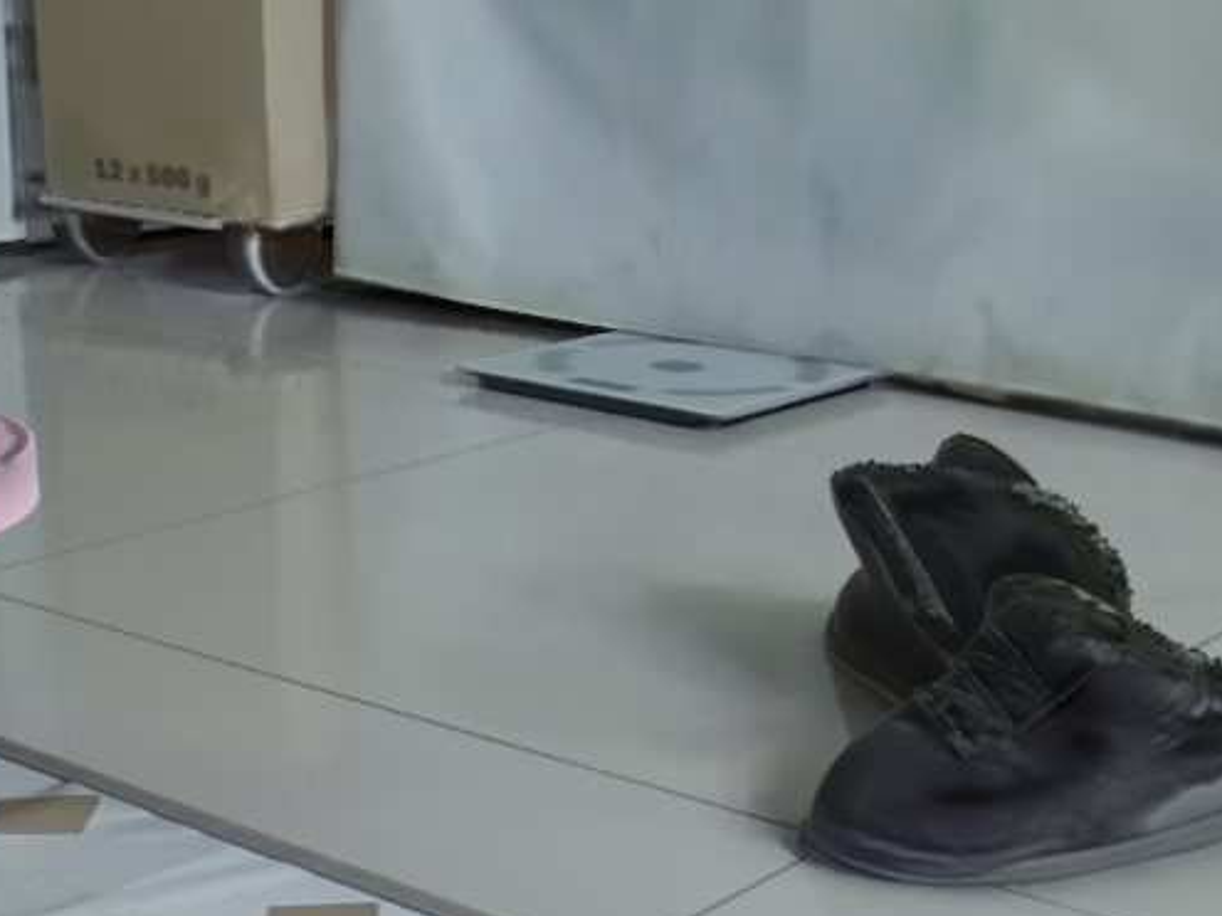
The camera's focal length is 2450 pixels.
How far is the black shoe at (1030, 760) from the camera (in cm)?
107.9
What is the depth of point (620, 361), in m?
1.97
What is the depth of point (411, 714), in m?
1.20
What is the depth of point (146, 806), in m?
1.05
